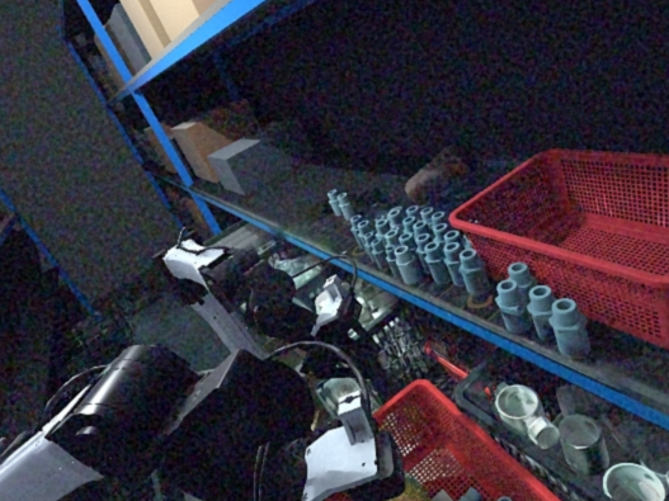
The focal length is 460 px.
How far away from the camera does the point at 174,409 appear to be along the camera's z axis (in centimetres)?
37.9

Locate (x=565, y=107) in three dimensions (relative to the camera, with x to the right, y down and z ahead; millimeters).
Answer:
(428, -267, 832)

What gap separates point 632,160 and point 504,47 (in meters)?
0.377

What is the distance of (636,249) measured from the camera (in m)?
0.625

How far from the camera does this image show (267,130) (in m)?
1.810

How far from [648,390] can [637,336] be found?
0.069 metres

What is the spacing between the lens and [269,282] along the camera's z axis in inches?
24.35

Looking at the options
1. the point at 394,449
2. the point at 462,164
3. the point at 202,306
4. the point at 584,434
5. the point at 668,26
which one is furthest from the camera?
the point at 462,164

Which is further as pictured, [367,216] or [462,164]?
[367,216]

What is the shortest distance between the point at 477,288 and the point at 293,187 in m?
0.957

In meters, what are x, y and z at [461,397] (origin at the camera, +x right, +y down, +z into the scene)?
(0.205, 0.236, 0.760)

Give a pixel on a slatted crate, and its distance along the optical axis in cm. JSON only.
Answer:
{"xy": [382, 390], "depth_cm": 109.4}

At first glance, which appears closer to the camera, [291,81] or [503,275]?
[503,275]

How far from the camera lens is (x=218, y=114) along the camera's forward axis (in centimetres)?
198.2

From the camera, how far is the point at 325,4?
4.106 ft

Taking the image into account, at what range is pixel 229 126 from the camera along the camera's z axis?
6.607 feet

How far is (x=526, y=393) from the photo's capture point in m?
0.773

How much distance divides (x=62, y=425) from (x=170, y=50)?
1.061 metres
